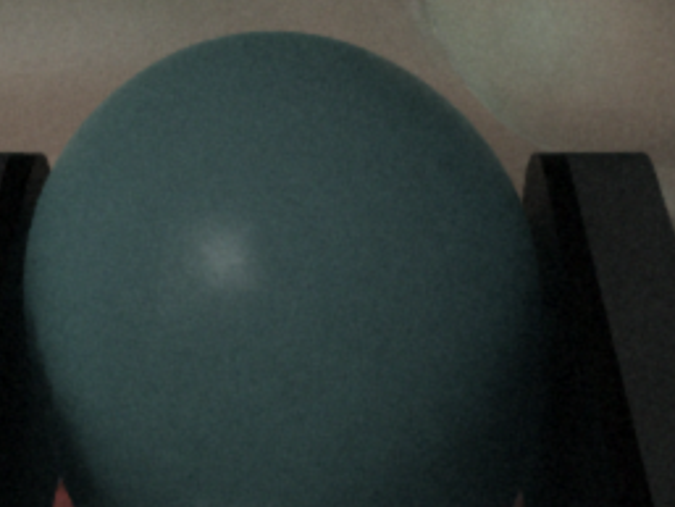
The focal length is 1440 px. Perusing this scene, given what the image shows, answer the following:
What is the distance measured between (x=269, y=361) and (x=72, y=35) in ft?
0.356

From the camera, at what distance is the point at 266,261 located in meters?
0.069

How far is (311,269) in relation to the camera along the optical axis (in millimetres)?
69

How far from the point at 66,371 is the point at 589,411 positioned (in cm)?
2.7

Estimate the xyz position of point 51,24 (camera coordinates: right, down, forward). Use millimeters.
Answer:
(-34, -27, 170)

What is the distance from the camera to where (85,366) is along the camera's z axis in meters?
0.073

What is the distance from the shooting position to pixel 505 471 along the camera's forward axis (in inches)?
3.24

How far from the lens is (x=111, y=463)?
7.5 centimetres

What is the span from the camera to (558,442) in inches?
3.23

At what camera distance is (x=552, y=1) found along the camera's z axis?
0.480 feet

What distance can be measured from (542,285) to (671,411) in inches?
0.65

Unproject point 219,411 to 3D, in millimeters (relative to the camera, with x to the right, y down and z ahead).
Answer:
(-6, 8, 70)

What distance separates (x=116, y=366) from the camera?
72 millimetres

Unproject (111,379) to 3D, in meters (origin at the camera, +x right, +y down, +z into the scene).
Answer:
(-0.011, 0.006, 0.072)

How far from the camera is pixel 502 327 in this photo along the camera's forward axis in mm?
75
